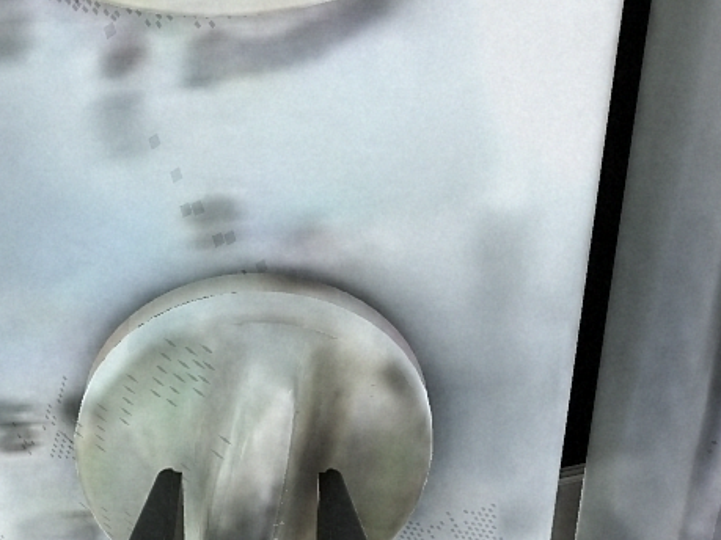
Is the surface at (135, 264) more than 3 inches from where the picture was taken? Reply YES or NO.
YES.
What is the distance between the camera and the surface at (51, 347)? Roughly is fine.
7 inches.
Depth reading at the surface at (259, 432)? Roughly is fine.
6 inches.
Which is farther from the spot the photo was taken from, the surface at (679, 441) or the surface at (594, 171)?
The surface at (679, 441).
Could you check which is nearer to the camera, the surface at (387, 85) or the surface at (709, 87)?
The surface at (387, 85).
